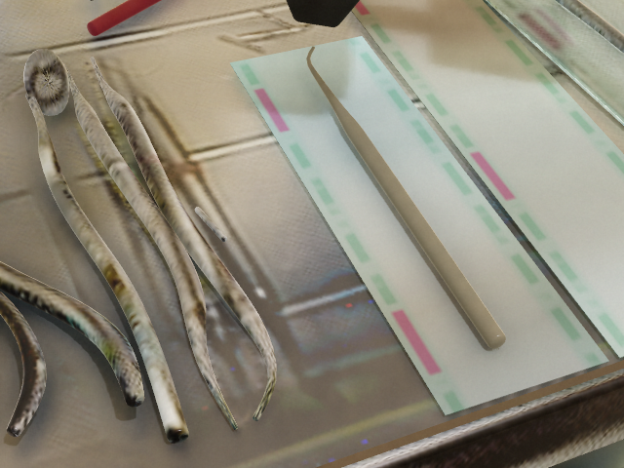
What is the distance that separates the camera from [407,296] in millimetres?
310

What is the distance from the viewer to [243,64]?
14.98 inches

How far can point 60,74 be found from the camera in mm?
360

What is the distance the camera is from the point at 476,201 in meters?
0.340

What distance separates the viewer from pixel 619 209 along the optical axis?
1.119ft

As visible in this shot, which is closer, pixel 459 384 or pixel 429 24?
pixel 459 384

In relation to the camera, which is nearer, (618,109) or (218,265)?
(218,265)

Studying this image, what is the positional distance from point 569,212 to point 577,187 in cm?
1.2

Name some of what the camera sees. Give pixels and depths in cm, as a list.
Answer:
- beige dental probe (364, 145): 34.6 cm
- steel dental pliers (57, 298): 29.4 cm
- slender metal instrument (171, 209): 32.3 cm
- red handled dental mirror (103, 20): 38.8 cm

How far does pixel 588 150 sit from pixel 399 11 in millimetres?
93

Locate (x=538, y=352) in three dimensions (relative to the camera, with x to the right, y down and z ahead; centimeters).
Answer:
(6.0, 3.1, 29.9)

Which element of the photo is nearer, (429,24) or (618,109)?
(618,109)

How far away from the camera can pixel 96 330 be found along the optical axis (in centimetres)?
28.5

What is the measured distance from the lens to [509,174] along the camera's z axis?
349 mm

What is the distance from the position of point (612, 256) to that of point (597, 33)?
0.370 ft

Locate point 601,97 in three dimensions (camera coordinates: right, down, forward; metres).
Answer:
(0.097, -0.046, 0.379)

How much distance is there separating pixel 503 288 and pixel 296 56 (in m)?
0.119

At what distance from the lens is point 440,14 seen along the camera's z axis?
1.343 ft
